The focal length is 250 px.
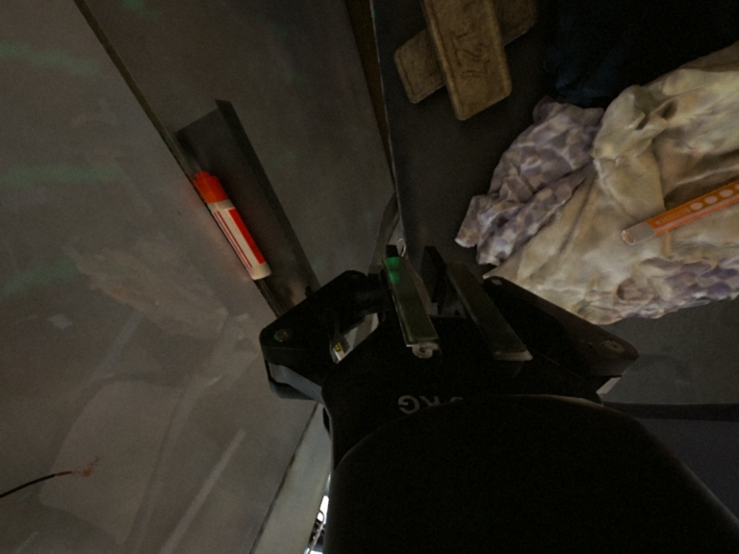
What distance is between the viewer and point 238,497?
256 millimetres

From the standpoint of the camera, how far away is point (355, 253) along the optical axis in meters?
0.610

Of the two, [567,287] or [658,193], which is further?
[567,287]

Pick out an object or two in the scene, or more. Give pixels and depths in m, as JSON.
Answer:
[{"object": "brown rectangular block", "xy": [420, 74], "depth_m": 0.259}, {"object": "purple patterned cloth", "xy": [532, 195], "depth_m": 0.300}, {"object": "red marker", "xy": [235, 229], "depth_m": 0.275}]

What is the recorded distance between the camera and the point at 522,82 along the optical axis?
266 millimetres

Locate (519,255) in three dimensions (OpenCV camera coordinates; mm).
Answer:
(209, -30, 343)

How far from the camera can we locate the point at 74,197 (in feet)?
0.577

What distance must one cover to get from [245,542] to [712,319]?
1.799m

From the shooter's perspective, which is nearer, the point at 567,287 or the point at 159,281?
the point at 159,281

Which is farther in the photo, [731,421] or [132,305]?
[731,421]

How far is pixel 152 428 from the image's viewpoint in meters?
0.199

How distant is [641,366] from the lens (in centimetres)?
126.9

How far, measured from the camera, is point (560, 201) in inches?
11.07

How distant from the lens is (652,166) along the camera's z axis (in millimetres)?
241

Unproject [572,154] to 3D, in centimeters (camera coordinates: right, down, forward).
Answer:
(21.2, -12.9, 25.7)

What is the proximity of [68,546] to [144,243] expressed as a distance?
0.205 meters

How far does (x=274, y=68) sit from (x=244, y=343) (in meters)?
0.442

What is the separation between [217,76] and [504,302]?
40.4 cm
